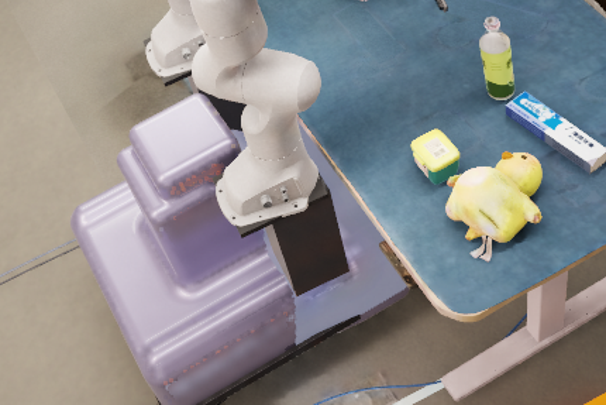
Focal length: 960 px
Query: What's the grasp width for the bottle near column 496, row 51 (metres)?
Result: 0.06 meters.
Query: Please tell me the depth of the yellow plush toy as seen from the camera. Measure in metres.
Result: 1.83 meters.
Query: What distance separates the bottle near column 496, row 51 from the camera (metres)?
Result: 1.98 meters.
